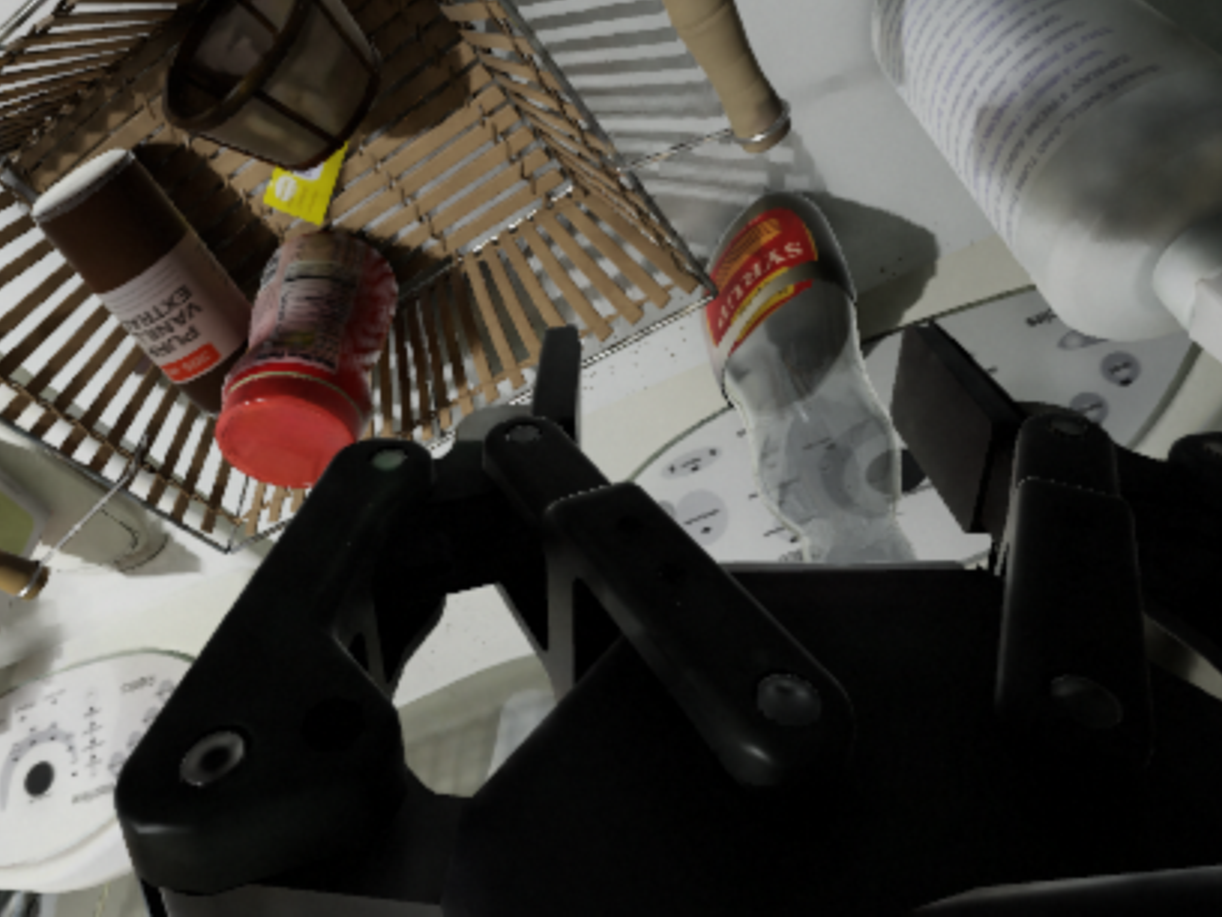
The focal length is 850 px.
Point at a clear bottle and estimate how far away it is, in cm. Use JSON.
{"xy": [813, 406], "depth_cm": 36.4}
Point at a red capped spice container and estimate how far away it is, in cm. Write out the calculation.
Location: (339, 334)
Opposite edges: (251, 311), (384, 341)
Size in pixels = √((384 - 251)² + (341 - 311)²) = 136 px
Real size ≈ 6.6 cm
Depth = focal length × real size / size in pixels = 850 × 6.6 / 136 = 41.2 cm
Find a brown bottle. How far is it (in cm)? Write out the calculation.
Location: (166, 277)
Opposite edges: (116, 318), (203, 244)
Size in pixels = √((203 - 116)² + (318 - 244)²) = 114 px
Real size ≈ 5.4 cm
Depth = focal length × real size / size in pixels = 850 × 5.4 / 114 = 40.3 cm
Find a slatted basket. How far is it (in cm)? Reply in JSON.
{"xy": [762, 127], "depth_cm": 29.5}
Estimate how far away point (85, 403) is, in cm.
54.7
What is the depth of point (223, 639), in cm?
8.5
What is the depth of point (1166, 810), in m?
0.070
